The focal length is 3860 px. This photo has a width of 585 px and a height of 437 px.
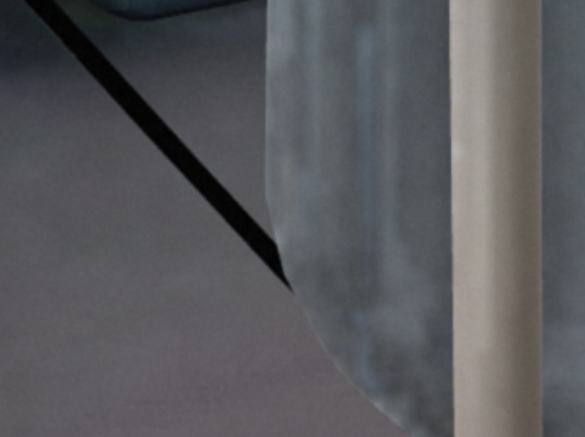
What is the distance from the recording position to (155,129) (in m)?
0.777

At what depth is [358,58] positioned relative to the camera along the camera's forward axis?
1.530 feet

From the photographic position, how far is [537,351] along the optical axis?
426 mm

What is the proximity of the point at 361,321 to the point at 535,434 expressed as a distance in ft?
0.183

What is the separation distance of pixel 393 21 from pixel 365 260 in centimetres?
3.2

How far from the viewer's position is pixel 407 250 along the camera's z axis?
46.9 centimetres

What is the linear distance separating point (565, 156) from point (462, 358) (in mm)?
36

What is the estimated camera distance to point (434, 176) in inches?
18.23

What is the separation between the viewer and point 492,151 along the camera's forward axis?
1.361ft

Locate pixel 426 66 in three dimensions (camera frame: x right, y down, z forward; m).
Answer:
(0.016, -0.018, 0.459)

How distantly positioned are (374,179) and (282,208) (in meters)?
0.024

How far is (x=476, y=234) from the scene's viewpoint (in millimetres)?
419

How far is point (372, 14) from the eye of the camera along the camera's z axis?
18.20 inches

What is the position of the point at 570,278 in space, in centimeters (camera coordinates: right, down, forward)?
(3.3, 0.7, 45.5)
